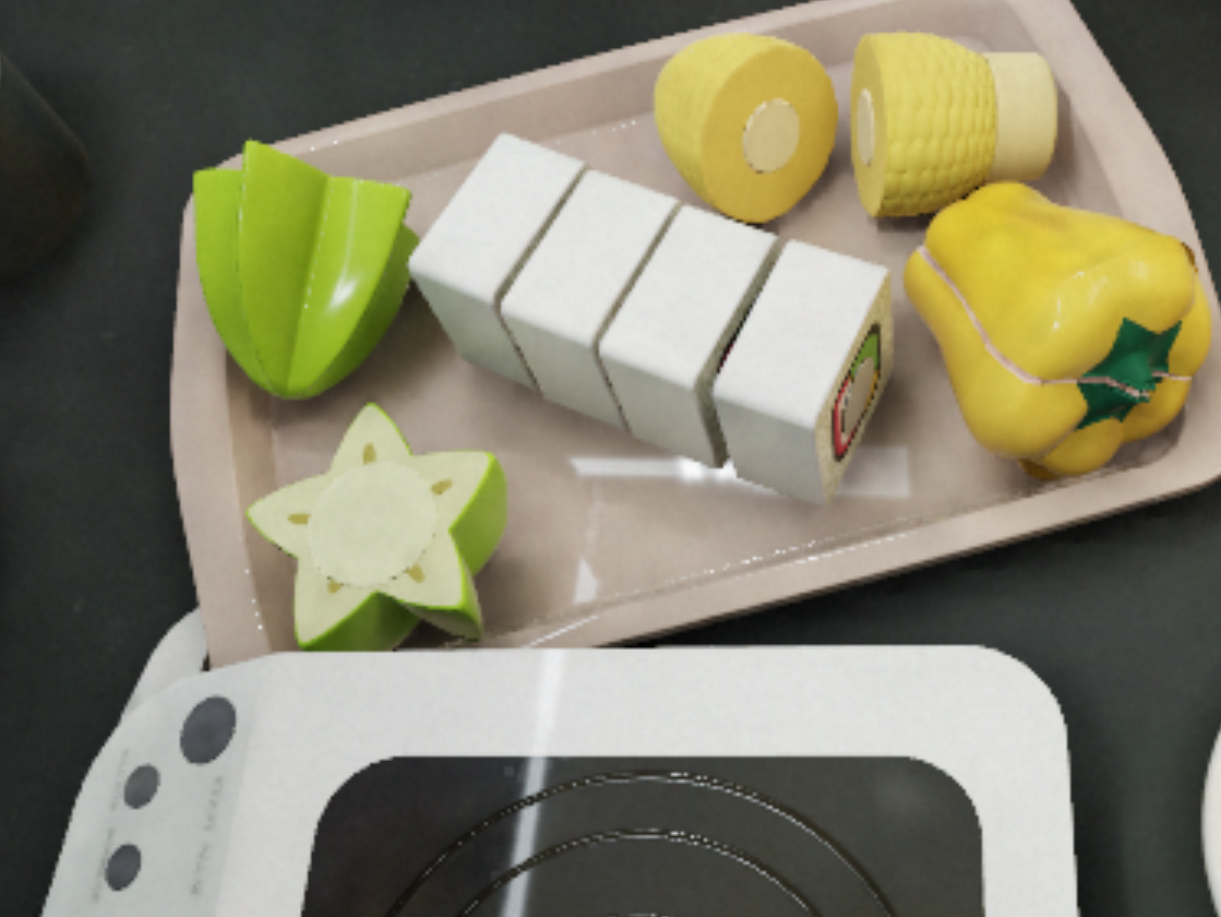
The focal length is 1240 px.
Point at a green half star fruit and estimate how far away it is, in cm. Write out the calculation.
Location: (299, 286)
Edges: (254, 379), (319, 170)
Size in the image = sqrt((319 - 254)^2 + (379 - 170)^2) = 219 px
Actual size ≈ 4.6 cm
Depth = focal length * actual size / size in the image = 1240 * 4.6 / 219 = 26.0 cm
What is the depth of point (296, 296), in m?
0.260
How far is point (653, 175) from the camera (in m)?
0.297
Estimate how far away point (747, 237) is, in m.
0.243
